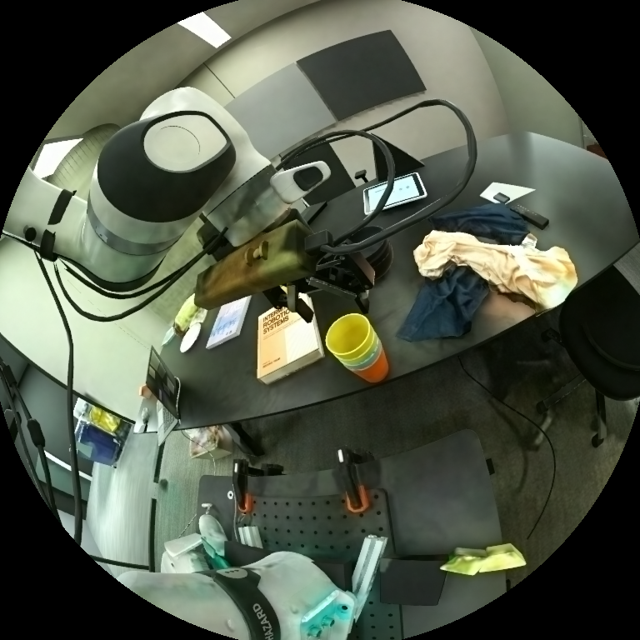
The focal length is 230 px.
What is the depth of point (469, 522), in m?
0.161
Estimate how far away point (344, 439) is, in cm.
109.6
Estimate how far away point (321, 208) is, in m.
1.200
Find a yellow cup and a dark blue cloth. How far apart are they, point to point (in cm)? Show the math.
Yellow cup: pixel (357, 330), depth ≈ 40.3 cm
Dark blue cloth: pixel (448, 310), depth ≈ 41.9 cm
Gap in the image plane ≈ 20.2 cm
Depth gap = 41.9 - 40.3 = 1.6 cm
Total distance = sqrt(gap in the image plane^2 + depth gap^2) = sqrt(20.2^2 + 1.6^2) = 20.3 cm
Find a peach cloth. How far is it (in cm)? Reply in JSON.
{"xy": [517, 278], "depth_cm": 33.2}
